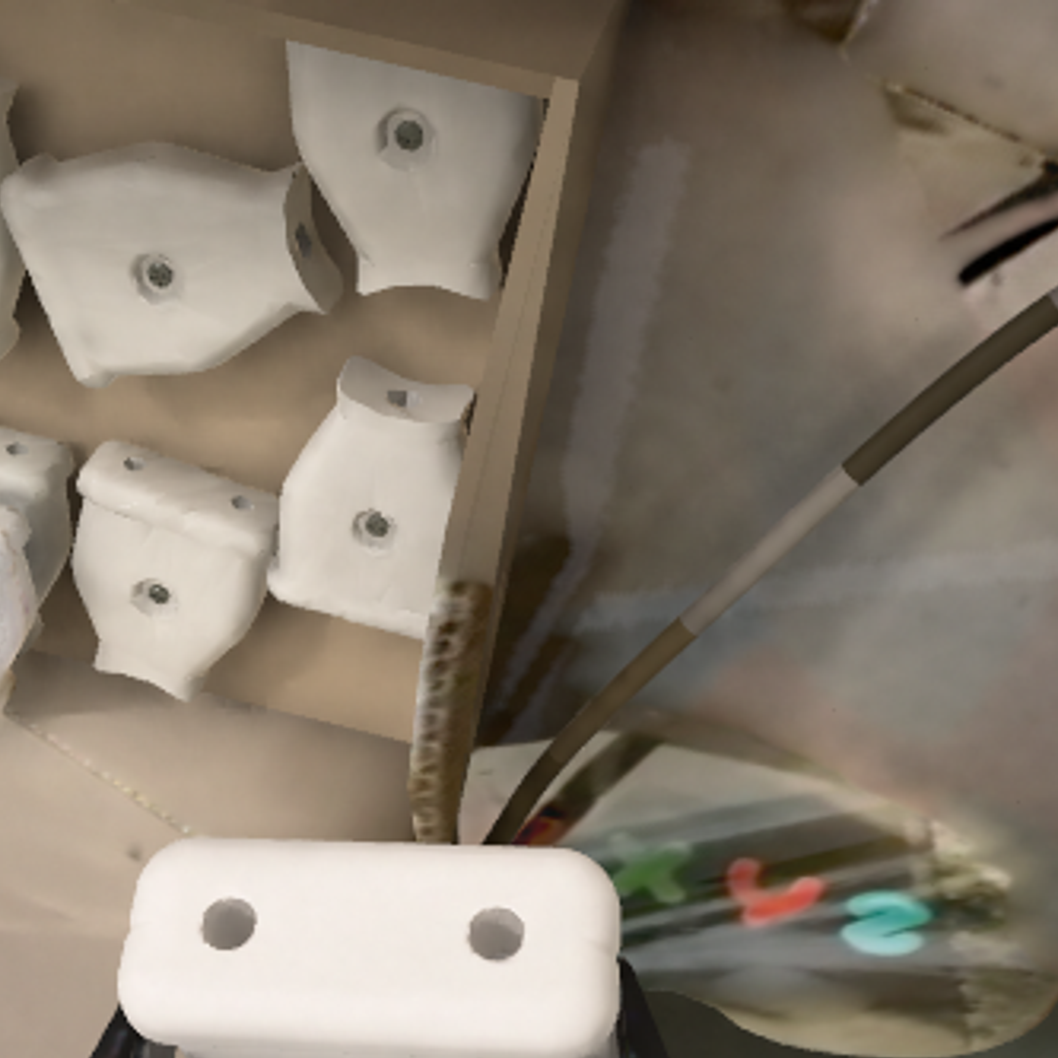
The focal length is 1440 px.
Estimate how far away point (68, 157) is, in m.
0.228
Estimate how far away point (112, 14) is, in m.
0.212
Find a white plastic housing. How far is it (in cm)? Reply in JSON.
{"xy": [309, 935], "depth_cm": 10.4}
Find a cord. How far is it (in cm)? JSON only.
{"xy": [570, 741], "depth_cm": 24.9}
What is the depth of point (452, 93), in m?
0.194
